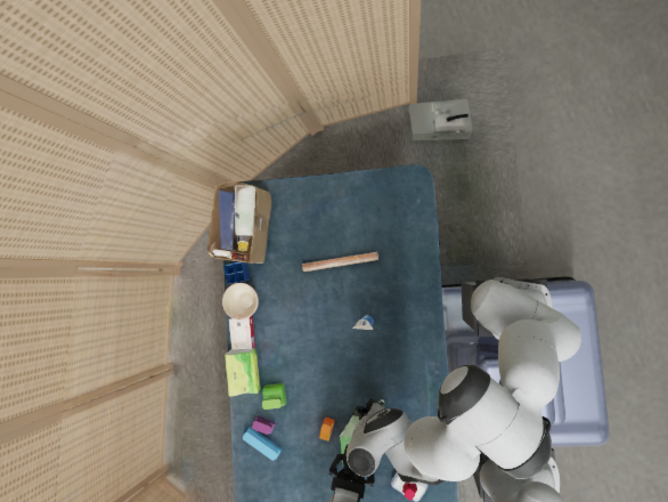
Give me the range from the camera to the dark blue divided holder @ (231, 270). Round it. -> 1.6 m
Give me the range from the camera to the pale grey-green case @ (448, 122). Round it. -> 2.1 m
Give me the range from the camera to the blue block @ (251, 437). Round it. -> 1.5 m
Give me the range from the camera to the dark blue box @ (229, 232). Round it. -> 1.4 m
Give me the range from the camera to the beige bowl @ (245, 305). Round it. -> 1.6 m
